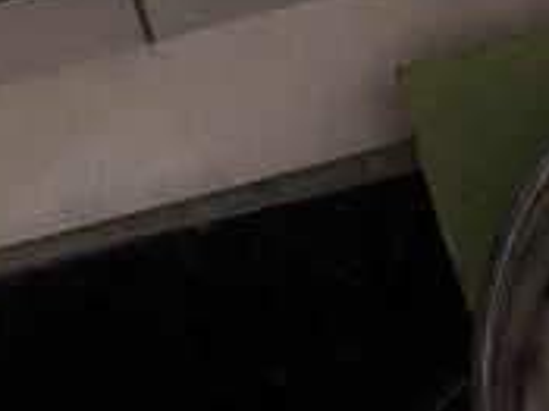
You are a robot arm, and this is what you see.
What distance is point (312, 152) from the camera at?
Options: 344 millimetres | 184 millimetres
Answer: 344 millimetres
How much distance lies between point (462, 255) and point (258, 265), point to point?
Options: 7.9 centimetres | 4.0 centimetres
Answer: 4.0 centimetres
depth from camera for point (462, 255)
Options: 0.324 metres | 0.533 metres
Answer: 0.324 metres
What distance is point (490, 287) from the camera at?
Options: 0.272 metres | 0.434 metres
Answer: 0.272 metres
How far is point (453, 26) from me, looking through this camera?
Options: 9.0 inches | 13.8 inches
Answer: 13.8 inches
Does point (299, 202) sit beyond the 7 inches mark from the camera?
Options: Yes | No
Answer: Yes
